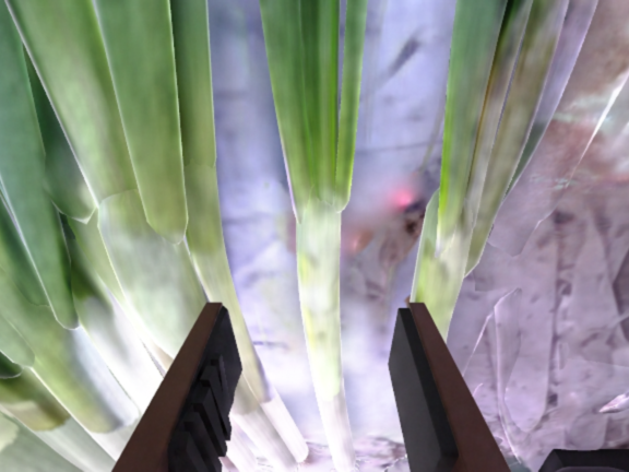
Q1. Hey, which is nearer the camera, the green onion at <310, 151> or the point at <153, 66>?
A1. The point at <153, 66>

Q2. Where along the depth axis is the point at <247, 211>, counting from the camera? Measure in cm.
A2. 17.7 cm

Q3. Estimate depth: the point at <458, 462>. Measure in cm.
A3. 5.3 cm

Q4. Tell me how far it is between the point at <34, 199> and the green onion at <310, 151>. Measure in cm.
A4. 10.4 cm

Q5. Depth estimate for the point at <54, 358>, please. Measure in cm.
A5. 15.0 cm

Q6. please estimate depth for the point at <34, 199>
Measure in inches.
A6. 4.4 in

